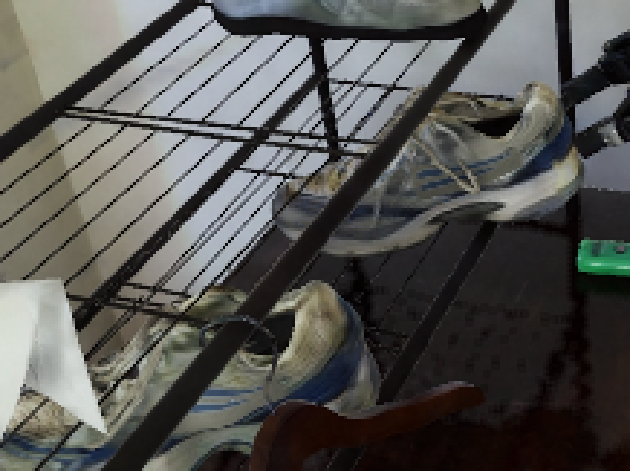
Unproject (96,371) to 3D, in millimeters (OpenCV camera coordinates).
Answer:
(-148, 93, 827)

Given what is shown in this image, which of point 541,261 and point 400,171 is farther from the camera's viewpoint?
point 541,261

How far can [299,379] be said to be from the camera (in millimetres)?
780

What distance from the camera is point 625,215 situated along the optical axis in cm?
121.7

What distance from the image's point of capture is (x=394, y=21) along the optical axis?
34.96 inches

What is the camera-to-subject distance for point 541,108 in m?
0.942

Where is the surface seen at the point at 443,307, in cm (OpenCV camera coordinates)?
(10.2, 5.7, 91.0)

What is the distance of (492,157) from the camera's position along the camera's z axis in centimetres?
94.4

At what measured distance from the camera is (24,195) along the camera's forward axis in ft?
6.606

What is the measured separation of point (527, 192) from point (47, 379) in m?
0.483

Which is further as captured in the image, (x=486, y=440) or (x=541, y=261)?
(x=541, y=261)

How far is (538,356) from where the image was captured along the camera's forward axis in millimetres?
1058

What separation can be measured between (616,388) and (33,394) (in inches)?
19.35

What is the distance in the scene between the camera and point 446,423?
3.314 ft

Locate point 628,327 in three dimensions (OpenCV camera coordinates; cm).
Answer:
(29.6, 8.8, 106.8)

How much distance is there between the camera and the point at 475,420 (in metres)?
1.006

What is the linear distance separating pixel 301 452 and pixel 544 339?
1.408 feet

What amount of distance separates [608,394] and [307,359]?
0.352 meters

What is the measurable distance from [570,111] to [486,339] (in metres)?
0.255

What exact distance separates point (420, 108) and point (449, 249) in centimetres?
41.7
